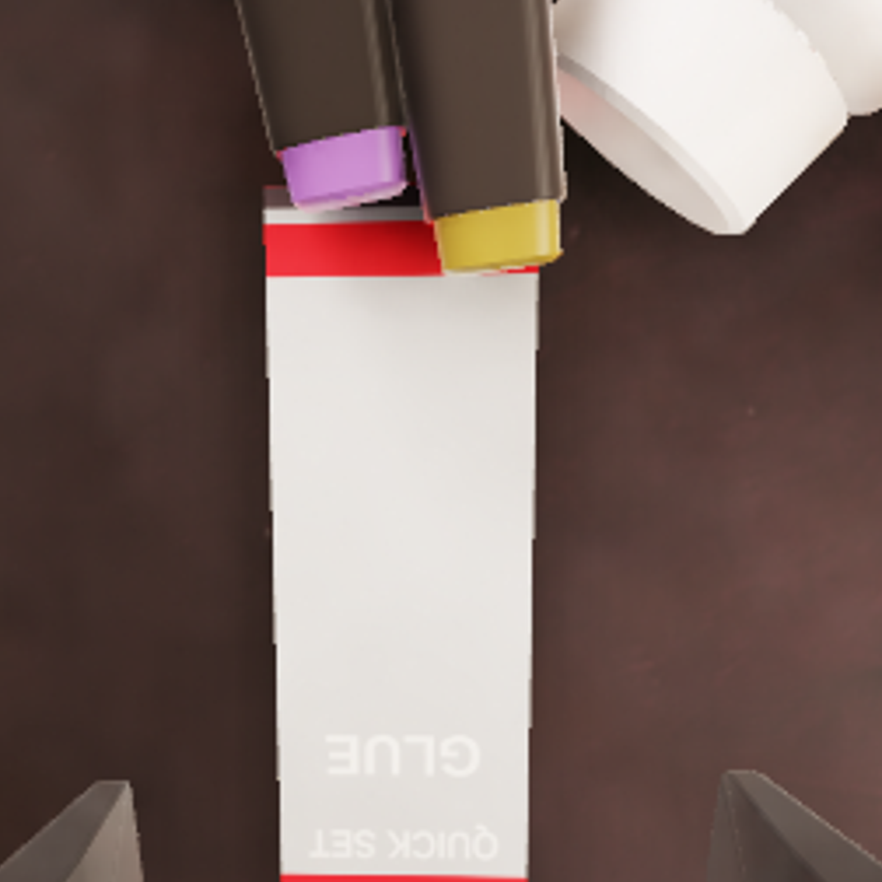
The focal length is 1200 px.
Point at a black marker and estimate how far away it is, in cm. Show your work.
Location: (456, 71)
Opposite edges: (392, 22), (549, 0)
Size in pixels = √((549 − 392)² + (22 − 0)²) = 159 px
Actual size ≈ 1.3 cm
Distance = focal length × actual size / size in pixels = 1200 × 1.3 / 159 = 9.8 cm
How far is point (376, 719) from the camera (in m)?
0.12
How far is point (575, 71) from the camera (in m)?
0.11
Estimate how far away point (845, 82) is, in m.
0.11
